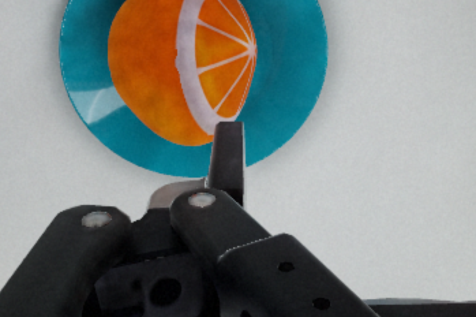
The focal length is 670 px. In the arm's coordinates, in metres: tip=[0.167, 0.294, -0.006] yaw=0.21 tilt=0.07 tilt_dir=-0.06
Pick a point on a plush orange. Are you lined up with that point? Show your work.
Plush orange: pixel (190, 41)
Spot straight below the gripper: (319, 46)
Gap right in the picture: about -0.045 m
Gap up in the picture: about 0.017 m
Picture right, in the arm's axes = (cos(yaw), sin(yaw)) = (cos(0.21), sin(0.21)) = (0.978, 0.208)
Picture up, in the arm's axes = (-sin(yaw), cos(yaw)) = (-0.208, 0.978)
Move = gap right * picture right + gap up * picture up = -0.045 * (0.978, 0.208) + 0.017 * (-0.208, 0.978) = (-0.048, 0.007) m
New position = tip + move = (0.167, 0.294) + (-0.048, 0.007) = (0.119, 0.301) m
Length of the move = sqrt((-0.048)^2 + 0.007^2) = 0.049 m
Lined up (within 0.02 m)? 0.049 >= 0.02, so no
